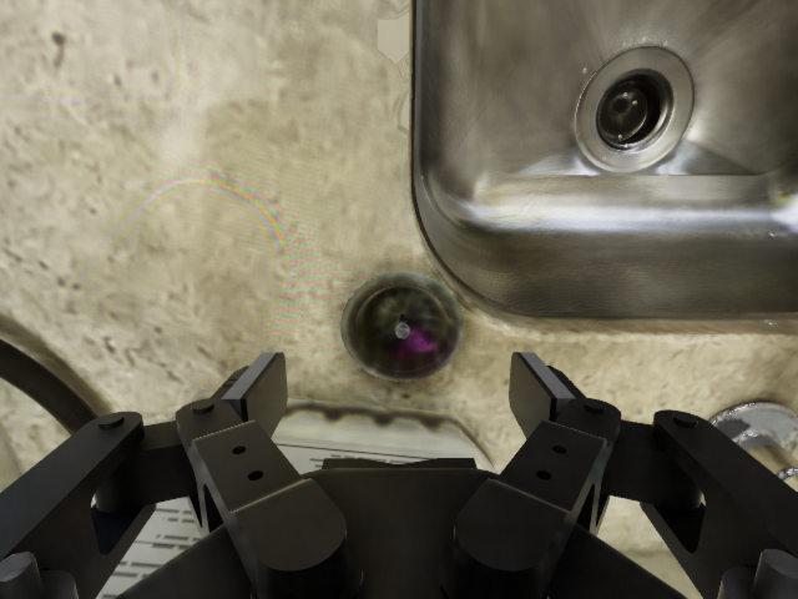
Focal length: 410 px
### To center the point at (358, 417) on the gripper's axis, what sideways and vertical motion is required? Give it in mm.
left 20 mm; down 47 mm

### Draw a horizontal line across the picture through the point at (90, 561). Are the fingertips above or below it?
above

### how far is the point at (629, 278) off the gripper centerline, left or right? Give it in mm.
right 149 mm

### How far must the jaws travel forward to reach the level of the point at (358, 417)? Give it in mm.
50 mm

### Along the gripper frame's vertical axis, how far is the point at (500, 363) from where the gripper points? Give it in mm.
down 20 mm

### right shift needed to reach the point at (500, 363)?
yes

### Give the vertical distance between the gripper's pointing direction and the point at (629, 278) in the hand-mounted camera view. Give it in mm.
up 12 mm

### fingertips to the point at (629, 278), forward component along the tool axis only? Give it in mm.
119 mm

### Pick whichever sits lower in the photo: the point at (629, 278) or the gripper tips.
the gripper tips

